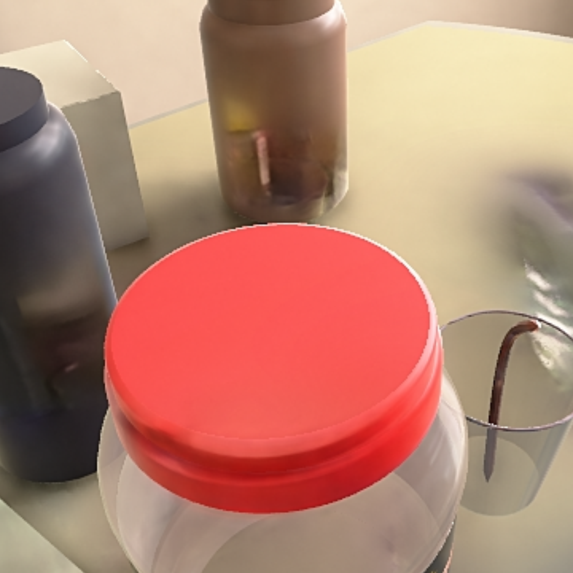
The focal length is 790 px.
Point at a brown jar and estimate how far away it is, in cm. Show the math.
Location: (296, 70)
Edges: (207, 90), (346, 88)
Apparent span = sqrt((346 - 207)^2 + (90 - 88)^2) = 139 px
Actual span ≈ 11.0 cm
Depth = focal length * actual span / apparent span = 790 * 11.0 / 139 = 62.5 cm
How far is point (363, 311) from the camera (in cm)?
27.7
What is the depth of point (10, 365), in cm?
39.9
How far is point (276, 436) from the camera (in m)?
0.23
